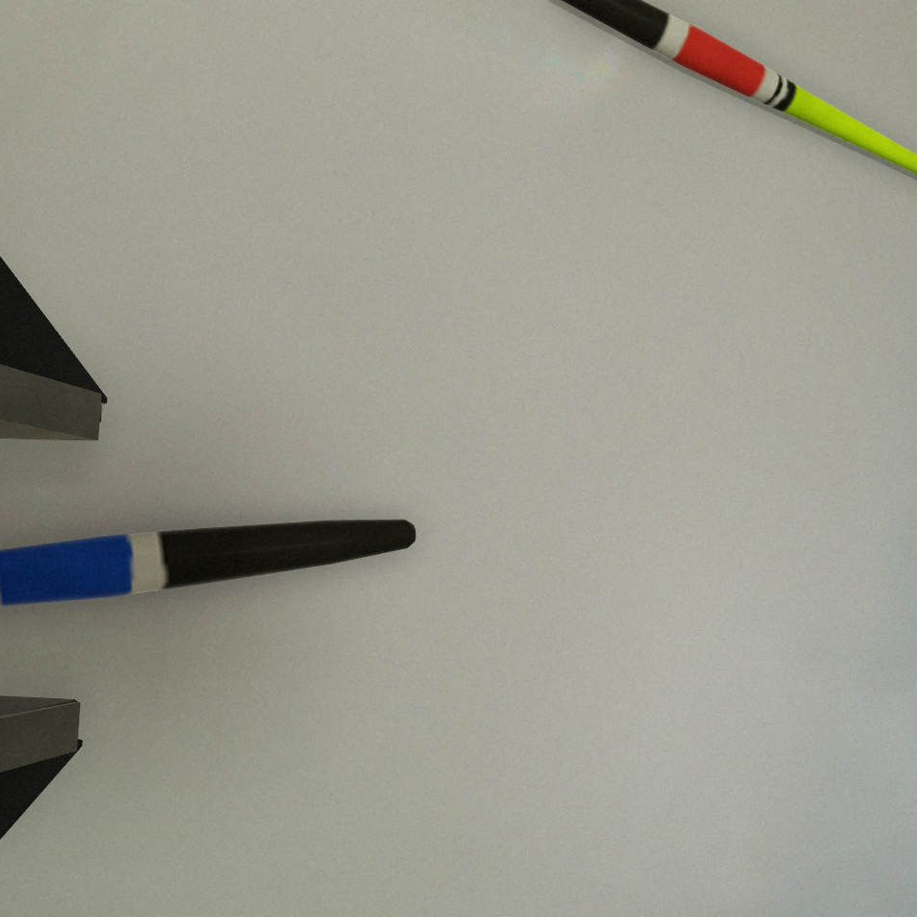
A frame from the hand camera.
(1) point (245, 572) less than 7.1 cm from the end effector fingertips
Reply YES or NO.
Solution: YES
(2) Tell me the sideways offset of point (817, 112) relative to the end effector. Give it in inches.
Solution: Looks like 4.5 in to the right.
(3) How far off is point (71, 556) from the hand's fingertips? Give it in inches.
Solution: About 1.4 in.
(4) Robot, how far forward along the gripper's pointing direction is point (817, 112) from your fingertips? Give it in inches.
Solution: 4.1 in forward.
